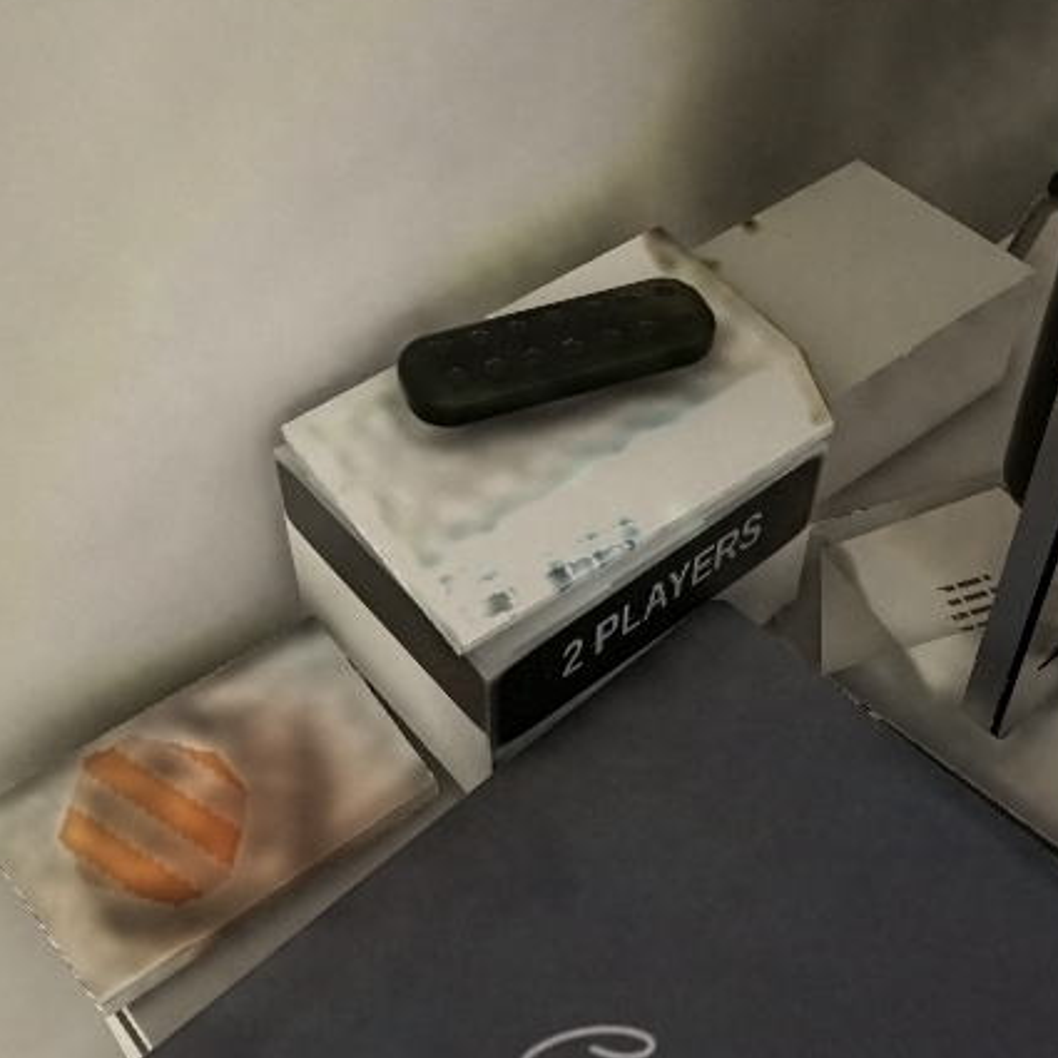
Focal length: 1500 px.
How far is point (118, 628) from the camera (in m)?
0.537
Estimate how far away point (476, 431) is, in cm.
51.5
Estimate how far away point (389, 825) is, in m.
0.519
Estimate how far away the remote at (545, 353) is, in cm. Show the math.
Actual size ~ 11.4 cm
Edges: (401, 390), (713, 312)
Apparent size = sqrt((713 - 401)**2 + (390 - 312)**2) = 322 px
Distance from the camera = focal length * actual size / apparent size = 1500 * 11.4 / 322 = 53.1 cm
